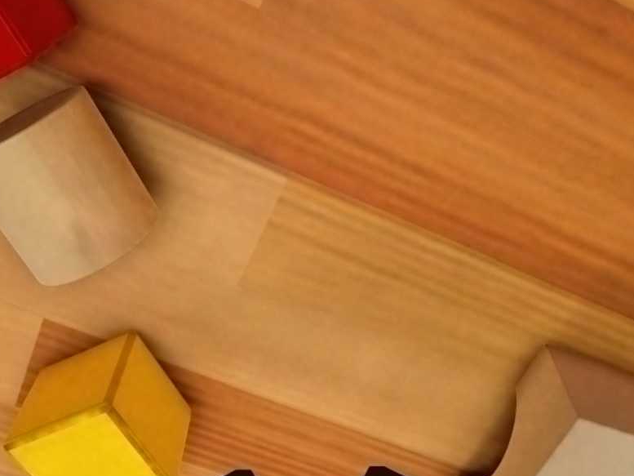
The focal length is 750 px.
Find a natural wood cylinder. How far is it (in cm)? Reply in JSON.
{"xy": [59, 141], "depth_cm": 13.7}
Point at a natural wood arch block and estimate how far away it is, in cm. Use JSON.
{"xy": [578, 473], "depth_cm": 17.3}
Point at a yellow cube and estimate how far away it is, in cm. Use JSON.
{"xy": [122, 443], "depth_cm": 16.9}
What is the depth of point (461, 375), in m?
0.195
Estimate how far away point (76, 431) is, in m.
0.167
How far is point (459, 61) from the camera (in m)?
0.153
